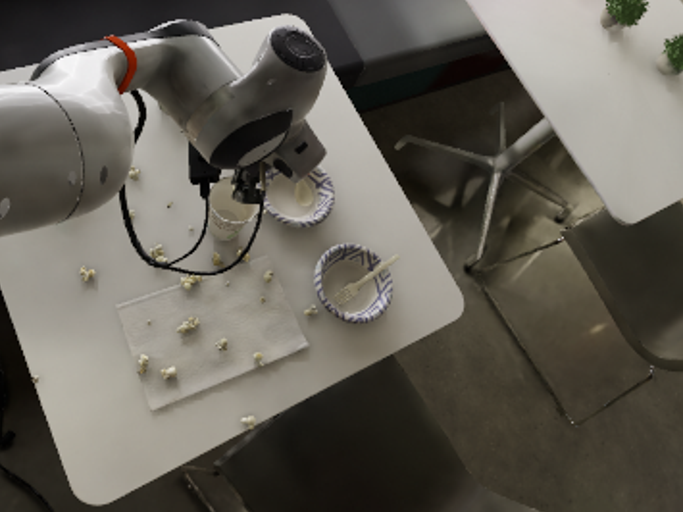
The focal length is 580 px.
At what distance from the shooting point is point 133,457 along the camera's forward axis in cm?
87.1

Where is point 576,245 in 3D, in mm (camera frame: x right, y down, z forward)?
(663, -34, 1730)

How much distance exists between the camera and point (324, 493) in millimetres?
1247

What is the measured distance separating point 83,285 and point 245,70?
1.822 ft

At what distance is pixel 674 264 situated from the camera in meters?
1.847

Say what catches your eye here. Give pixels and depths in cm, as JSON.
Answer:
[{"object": "paper bowl", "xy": [374, 299], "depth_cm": 109.8}, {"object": "white paper sheet", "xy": [231, 316], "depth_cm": 99.6}, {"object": "plant", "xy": [620, 12], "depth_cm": 157.2}]

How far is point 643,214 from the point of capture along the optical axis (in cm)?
143.2

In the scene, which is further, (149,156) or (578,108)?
(578,108)

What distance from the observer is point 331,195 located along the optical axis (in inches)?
43.77

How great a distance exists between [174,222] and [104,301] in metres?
0.183

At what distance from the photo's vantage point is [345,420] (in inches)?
51.39

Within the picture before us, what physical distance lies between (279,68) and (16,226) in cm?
32.7

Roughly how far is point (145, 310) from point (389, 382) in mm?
637

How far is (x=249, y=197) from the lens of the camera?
2.726 feet

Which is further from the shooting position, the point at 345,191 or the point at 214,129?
the point at 345,191

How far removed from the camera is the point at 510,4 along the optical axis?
154.9 centimetres

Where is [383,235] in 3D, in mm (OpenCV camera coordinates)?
(80, -42, 1165)

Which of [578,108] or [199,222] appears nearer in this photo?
[199,222]
